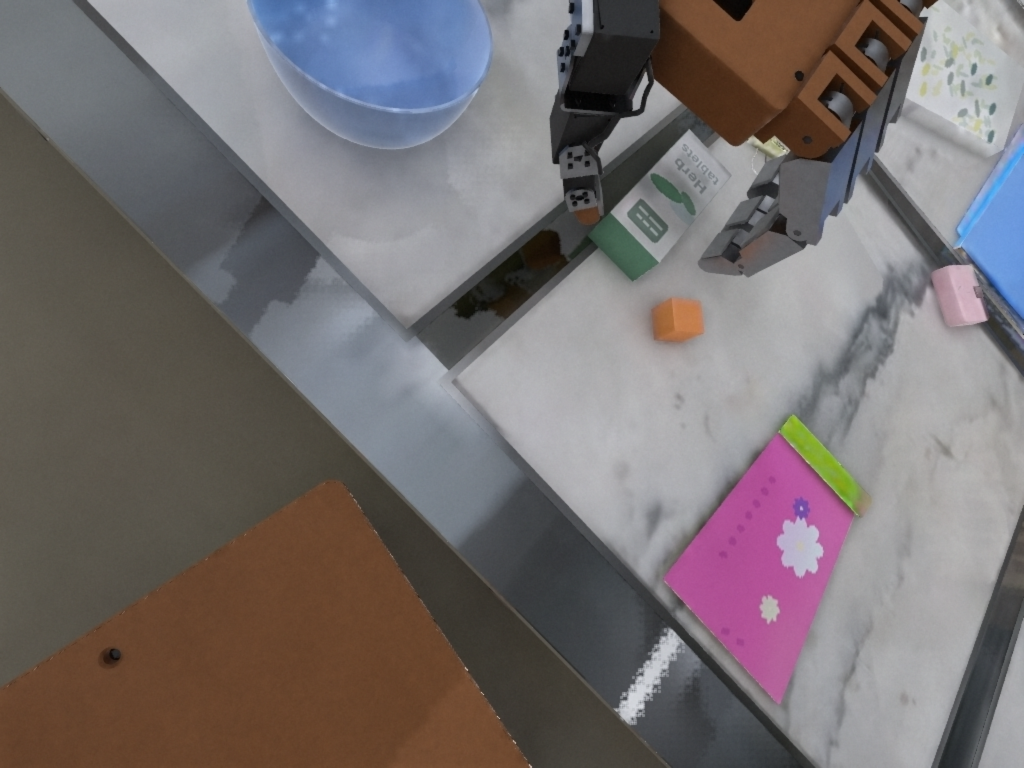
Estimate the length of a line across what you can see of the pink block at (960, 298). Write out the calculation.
Actual span ≈ 6.9 cm
Edges: (950, 266), (969, 324)
Apparent span = sqrt((969 - 950)^2 + (324 - 266)^2) = 61 px
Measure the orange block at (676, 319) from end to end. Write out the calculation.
Actual span ≈ 4.0 cm
Edges: (652, 322), (702, 317)
Apparent span = sqrt((702 - 652)^2 + (322 - 317)^2) = 50 px
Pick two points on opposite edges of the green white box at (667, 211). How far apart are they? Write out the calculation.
Actual span ≈ 5.6 cm
Edges: (637, 183), (686, 229)
Apparent span = sqrt((686 - 637)^2 + (229 - 183)^2) = 67 px
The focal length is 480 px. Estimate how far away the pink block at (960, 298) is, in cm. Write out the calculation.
Depth = focal length * actual span / apparent span = 480 * 6.9 / 61 = 54.3 cm
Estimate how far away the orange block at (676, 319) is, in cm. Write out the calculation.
Depth = focal length * actual span / apparent span = 480 * 4.0 / 50 = 38.4 cm
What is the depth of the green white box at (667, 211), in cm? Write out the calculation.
Depth = focal length * actual span / apparent span = 480 * 5.6 / 67 = 40.1 cm
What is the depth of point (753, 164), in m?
0.492
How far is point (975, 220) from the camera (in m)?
0.592
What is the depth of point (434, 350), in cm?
34.4
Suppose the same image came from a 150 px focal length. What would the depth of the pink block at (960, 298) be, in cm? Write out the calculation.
Depth = focal length * actual span / apparent span = 150 * 6.9 / 61 = 17.0 cm
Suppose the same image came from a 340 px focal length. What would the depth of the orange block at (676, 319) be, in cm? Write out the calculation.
Depth = focal length * actual span / apparent span = 340 * 4.0 / 50 = 27.2 cm
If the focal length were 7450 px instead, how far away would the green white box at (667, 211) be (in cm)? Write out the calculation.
Depth = focal length * actual span / apparent span = 7450 * 5.6 / 67 = 622.7 cm
